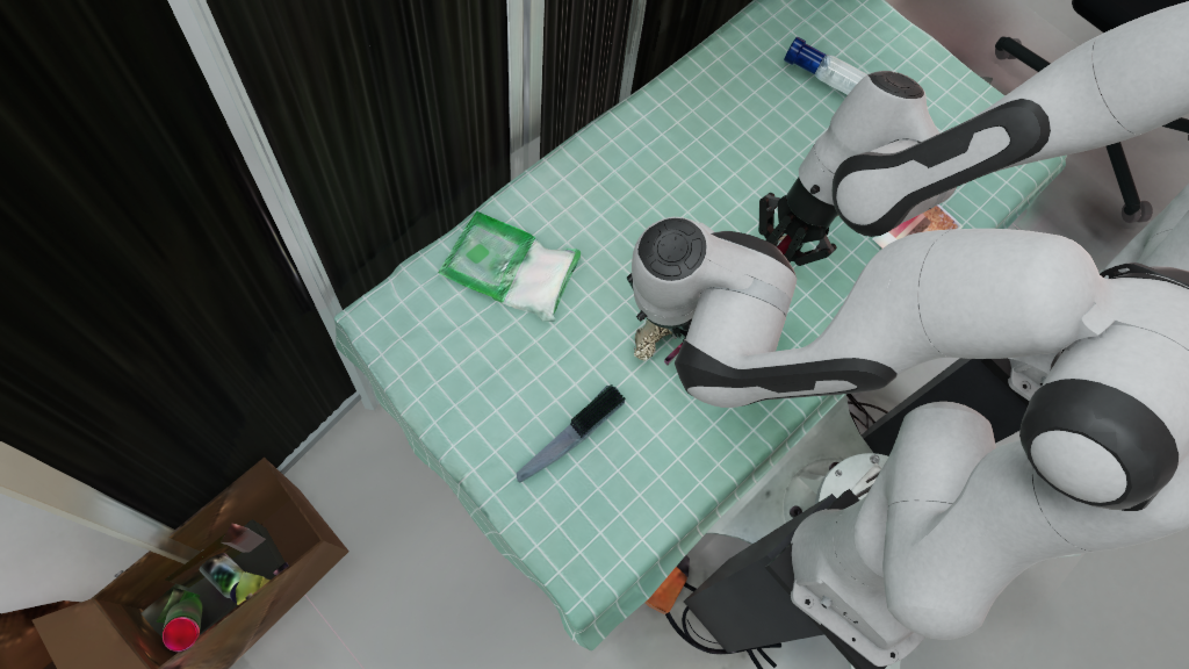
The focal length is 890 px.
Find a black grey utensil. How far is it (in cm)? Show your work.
Location: (563, 446)
Edges: (521, 483), (619, 391)
Span in pixels = √((619 − 521)² + (483 − 391)²) = 134 px
True span ≈ 19.8 cm
Distance from the camera = focal length × true span / span in pixels = 890 × 19.8 / 134 = 131.5 cm
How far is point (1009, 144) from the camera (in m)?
0.93
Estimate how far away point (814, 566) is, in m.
1.20
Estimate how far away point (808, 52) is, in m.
1.58
